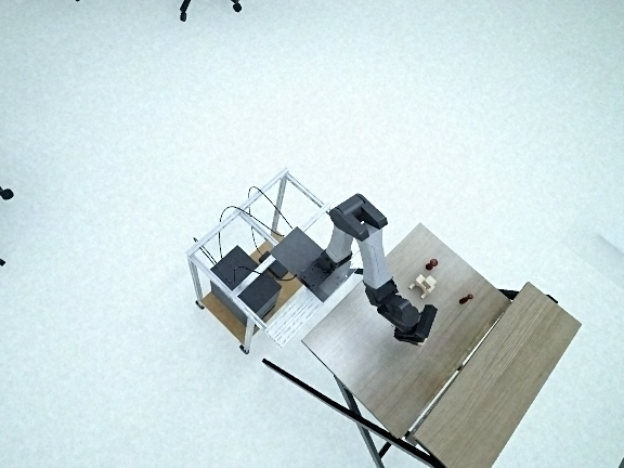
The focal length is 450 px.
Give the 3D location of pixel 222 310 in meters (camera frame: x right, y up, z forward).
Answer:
(-0.398, -0.339, 1.977)

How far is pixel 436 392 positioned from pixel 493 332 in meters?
0.256

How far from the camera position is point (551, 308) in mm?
1472

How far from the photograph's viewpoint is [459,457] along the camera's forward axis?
124.1 centimetres

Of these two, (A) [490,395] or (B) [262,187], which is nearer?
(A) [490,395]

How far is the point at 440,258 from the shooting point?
163.5cm

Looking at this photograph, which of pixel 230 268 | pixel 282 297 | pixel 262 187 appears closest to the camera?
pixel 262 187

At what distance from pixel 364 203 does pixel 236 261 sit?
0.741 meters

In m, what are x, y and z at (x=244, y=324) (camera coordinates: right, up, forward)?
(-0.296, -0.392, 1.942)

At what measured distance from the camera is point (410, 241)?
164.5cm

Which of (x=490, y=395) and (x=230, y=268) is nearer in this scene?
(x=490, y=395)

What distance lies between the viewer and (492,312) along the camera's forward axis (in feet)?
5.187

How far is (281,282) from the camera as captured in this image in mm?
2077

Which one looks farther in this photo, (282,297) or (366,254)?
(282,297)

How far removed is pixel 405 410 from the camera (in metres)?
1.399

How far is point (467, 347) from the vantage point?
4.971 ft

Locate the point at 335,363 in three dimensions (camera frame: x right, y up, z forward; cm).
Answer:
(7.1, -40.4, 142.1)

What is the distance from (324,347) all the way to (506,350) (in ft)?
1.763

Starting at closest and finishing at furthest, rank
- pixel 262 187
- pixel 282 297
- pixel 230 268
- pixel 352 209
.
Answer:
pixel 352 209 → pixel 262 187 → pixel 230 268 → pixel 282 297

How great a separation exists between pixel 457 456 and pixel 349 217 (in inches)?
27.79

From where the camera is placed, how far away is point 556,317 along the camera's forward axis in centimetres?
146.0

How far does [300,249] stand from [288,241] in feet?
0.169

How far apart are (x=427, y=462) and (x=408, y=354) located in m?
0.321
